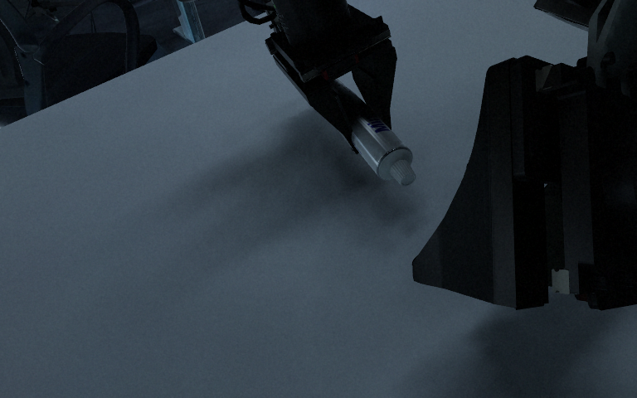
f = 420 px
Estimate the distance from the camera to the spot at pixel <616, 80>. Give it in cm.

Roughly 16.8 cm.

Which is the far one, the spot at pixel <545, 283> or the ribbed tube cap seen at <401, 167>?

The ribbed tube cap seen at <401, 167>.

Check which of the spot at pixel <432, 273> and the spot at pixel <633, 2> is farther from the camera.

The spot at pixel <432, 273>.

